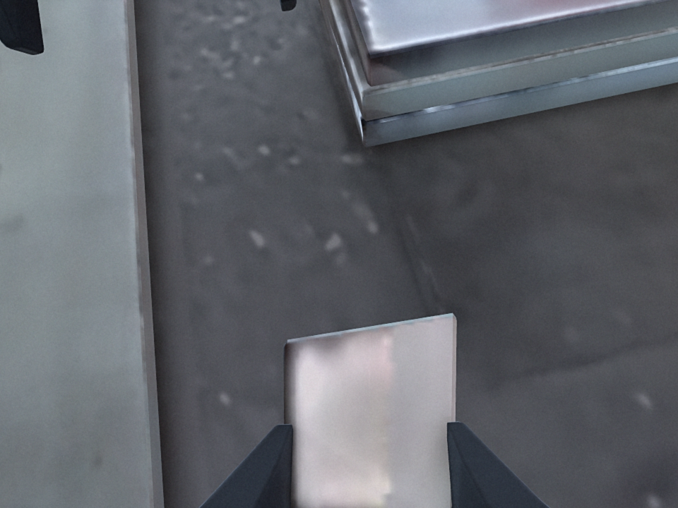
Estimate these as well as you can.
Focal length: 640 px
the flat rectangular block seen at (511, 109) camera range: 0.23 meters.
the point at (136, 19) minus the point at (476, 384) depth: 0.07 meters.
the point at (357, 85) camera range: 0.21 meters.
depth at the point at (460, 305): 0.21 meters.
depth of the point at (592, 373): 0.19 meters.
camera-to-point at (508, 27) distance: 0.19 meters.
